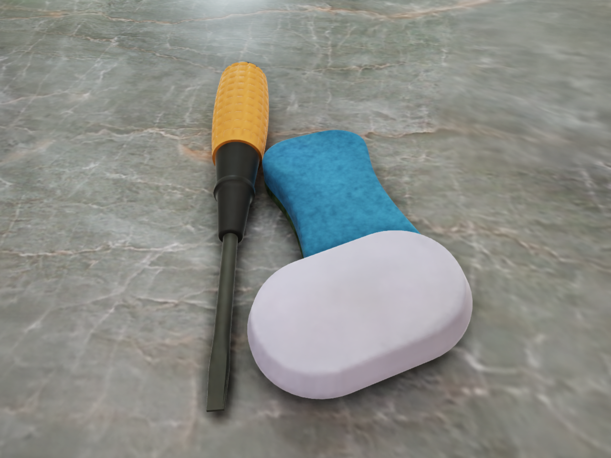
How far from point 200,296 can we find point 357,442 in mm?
67

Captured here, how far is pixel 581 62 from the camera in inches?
10.91

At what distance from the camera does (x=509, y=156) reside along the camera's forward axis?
0.22 meters

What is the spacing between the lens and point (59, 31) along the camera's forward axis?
12.66 inches

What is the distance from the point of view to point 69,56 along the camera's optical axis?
29.9 centimetres

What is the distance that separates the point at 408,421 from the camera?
0.14 meters

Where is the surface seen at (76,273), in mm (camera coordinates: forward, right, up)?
(186, -76, -15)

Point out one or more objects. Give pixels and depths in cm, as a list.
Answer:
- lilac soap (372, 289): 14.5 cm
- screwdriver (247, 97): 22.3 cm

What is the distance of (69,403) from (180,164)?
106 mm

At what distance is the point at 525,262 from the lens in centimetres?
18.4

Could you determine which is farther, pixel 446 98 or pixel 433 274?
pixel 446 98

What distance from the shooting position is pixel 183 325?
17.0 centimetres

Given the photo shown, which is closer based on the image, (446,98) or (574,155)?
(574,155)

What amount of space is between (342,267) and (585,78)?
188mm

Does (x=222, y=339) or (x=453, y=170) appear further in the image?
(x=453, y=170)

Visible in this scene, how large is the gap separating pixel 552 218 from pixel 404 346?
9.6 centimetres

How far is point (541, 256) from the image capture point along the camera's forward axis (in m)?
0.18

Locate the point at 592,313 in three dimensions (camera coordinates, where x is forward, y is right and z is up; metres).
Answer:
(0.168, 0.086, -0.025)
